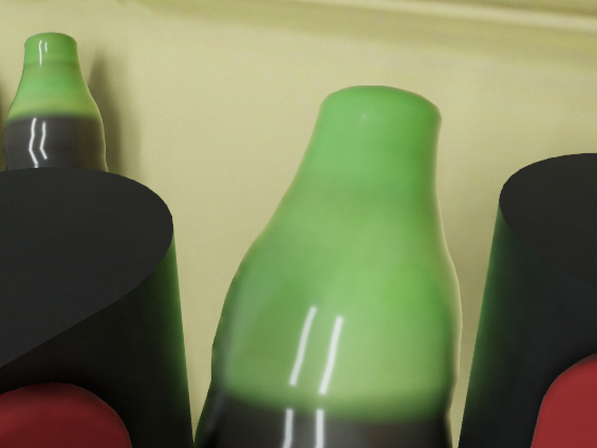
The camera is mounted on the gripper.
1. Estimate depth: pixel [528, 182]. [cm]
Depth: 6.2 centimetres.
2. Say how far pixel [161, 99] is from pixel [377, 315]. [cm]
They're about 14.9 centimetres apart.
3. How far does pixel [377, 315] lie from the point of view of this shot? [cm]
I'd say 6.8 centimetres.
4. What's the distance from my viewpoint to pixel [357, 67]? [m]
Close to 0.175 metres.
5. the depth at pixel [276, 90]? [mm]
Roughly 185 millimetres from the viewpoint.
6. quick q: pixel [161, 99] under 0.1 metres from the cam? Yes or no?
no
